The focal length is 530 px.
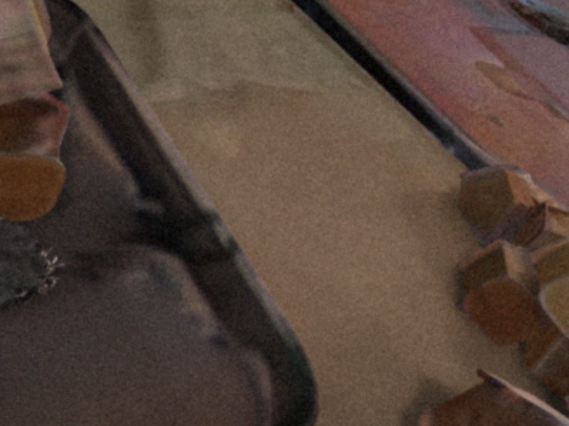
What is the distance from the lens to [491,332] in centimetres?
43.3

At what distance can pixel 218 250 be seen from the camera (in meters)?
0.29

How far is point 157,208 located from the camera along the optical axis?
31.6 centimetres

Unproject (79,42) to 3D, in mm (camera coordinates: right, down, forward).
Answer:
(-142, -118, 353)

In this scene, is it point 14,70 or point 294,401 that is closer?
point 14,70

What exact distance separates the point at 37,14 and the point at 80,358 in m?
0.17

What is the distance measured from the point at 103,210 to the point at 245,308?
10.0 cm

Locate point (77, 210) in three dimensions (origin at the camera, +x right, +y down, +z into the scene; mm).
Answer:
(-117, -1, 290)

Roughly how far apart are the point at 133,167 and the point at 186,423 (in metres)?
0.16

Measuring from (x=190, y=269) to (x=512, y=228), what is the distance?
0.34 meters

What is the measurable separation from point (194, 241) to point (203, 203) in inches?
0.90

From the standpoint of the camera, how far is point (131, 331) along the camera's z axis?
26.3 cm

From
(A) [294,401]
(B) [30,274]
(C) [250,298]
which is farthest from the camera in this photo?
(C) [250,298]

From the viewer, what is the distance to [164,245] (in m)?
0.31

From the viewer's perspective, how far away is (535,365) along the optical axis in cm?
42.1

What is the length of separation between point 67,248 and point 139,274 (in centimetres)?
4.0

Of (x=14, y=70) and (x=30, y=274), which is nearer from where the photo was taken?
(x=14, y=70)

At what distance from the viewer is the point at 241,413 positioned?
0.27m

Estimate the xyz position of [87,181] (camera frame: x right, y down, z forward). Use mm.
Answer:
(-118, -19, 307)

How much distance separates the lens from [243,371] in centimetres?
28.4

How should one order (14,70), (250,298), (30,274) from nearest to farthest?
(14,70) → (30,274) → (250,298)

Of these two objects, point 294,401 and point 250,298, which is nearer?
point 294,401

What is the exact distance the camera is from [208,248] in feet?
0.98
